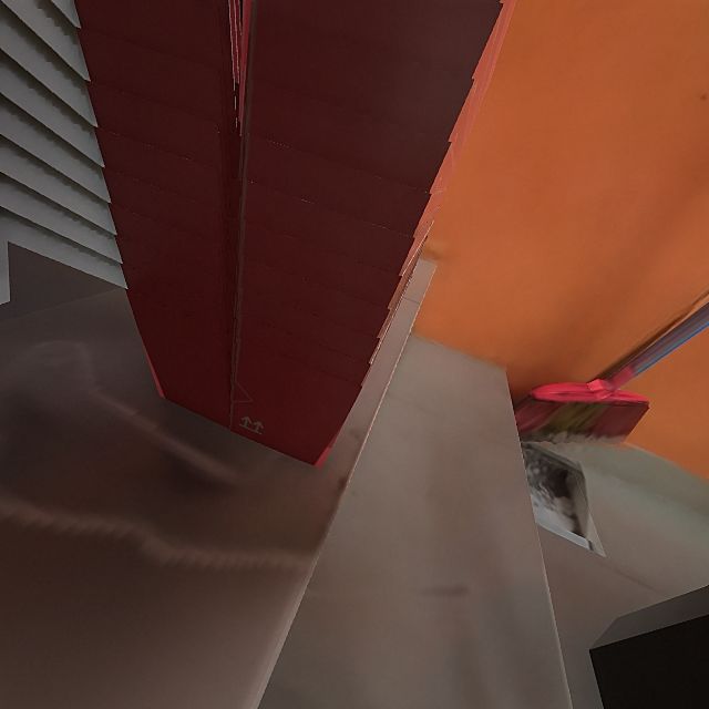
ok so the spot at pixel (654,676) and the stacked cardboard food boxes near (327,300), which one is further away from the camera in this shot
The spot at pixel (654,676), I'd say.
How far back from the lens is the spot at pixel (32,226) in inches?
About 4.0 in from the camera.
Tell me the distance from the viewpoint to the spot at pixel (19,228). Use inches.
The spot at pixel (19,228) sits about 3.9 in away.
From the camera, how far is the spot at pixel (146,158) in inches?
Looks like 3.9 in.
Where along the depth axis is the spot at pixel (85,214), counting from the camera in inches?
Somewhere near 4.3 in.
